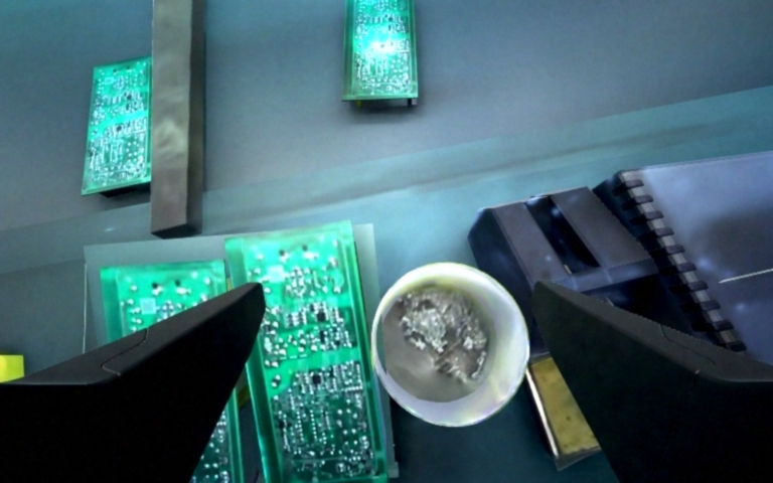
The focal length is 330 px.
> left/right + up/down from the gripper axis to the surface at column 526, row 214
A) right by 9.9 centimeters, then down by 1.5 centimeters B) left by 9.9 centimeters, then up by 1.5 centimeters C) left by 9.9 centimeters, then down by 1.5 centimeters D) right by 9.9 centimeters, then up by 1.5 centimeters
A
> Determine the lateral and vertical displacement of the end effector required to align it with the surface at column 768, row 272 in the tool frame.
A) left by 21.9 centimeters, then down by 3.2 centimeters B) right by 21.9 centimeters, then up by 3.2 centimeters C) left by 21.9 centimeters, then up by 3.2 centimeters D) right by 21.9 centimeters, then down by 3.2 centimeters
D
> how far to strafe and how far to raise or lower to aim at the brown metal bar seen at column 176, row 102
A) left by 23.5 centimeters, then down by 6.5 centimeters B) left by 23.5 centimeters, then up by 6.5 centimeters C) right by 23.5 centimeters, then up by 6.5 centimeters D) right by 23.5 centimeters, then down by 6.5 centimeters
B
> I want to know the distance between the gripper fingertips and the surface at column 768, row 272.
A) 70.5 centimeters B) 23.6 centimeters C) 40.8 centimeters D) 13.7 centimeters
B
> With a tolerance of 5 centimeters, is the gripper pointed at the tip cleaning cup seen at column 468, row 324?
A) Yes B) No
B
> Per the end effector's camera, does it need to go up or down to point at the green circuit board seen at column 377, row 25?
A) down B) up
B
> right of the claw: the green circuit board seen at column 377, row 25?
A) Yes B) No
B
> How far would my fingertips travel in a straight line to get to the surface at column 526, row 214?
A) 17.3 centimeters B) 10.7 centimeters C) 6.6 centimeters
A
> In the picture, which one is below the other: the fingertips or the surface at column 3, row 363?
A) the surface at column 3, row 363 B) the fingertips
A
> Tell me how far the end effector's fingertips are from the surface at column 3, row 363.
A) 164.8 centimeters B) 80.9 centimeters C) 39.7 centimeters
C
